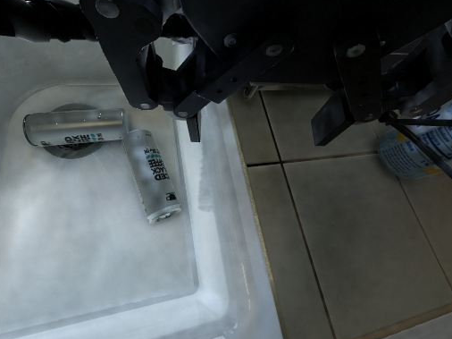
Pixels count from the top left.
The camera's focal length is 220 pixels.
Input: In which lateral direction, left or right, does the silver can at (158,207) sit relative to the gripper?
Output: It's left for the silver can at (158,207).
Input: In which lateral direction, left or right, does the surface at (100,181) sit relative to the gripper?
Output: It's left for the surface at (100,181).
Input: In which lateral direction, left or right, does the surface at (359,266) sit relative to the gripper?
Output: It's right for the surface at (359,266).
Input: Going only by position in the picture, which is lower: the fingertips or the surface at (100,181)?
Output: The surface at (100,181) is lower in the picture.
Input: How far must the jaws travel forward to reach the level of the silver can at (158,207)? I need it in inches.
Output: Around 7.5 in forward.
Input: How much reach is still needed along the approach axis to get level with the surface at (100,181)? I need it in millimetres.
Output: Still 231 mm.
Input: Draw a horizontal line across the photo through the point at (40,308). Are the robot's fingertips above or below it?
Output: The robot's fingertips appear above the point at (40,308) in the photo.
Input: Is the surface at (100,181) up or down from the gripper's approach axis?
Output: Go up.
